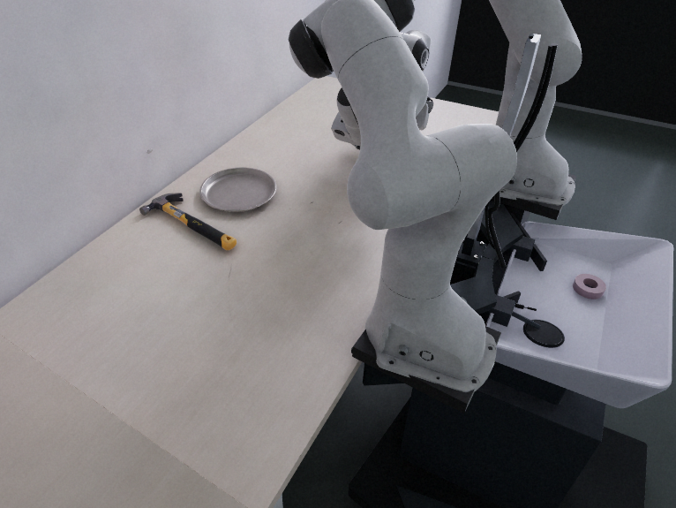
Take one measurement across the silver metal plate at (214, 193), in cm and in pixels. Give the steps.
Real size ~ 20.3 cm
Opposite edges: (199, 189), (276, 189)
Size in pixels = 276 - 199 = 77 px
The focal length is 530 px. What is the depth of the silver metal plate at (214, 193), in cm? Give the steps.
Distance from the camera = focal length * real size / size in pixels = 530 * 20.3 / 77 = 139.7 cm
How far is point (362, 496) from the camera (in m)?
1.445
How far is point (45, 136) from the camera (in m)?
1.067
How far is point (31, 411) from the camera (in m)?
0.906
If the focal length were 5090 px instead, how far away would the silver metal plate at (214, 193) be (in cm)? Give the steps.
Distance from the camera = focal length * real size / size in pixels = 5090 * 20.3 / 77 = 1341.9 cm
